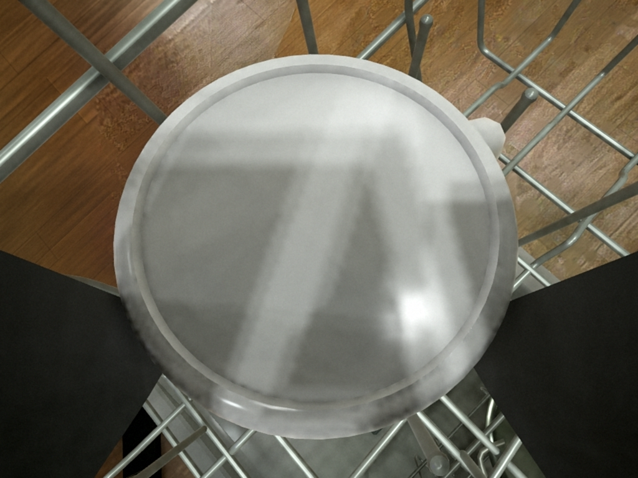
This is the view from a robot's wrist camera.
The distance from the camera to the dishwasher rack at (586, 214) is 11.5 cm.
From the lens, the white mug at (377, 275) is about 6.5 cm away.
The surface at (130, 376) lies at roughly 6.9 cm from the camera.
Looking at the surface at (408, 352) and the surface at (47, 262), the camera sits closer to the surface at (408, 352).
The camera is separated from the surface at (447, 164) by 7.1 cm.
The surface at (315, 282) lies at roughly 6.4 cm from the camera.
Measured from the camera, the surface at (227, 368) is 6.0 cm away.
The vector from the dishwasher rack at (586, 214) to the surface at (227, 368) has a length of 12.0 cm.
